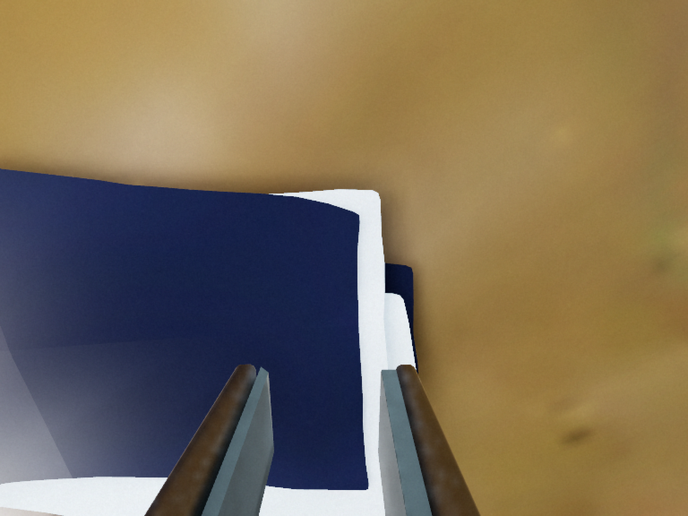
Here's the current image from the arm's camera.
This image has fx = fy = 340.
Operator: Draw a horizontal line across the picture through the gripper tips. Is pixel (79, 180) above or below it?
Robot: above
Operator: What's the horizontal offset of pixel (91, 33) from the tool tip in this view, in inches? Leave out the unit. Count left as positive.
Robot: 3
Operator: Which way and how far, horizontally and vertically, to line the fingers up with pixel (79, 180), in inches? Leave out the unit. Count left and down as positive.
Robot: (3, -2)
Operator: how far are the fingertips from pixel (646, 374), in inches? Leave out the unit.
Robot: 4
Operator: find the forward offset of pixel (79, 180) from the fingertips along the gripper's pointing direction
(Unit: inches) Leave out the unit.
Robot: 2
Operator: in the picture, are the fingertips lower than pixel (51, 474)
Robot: no
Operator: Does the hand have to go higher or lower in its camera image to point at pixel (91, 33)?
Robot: up
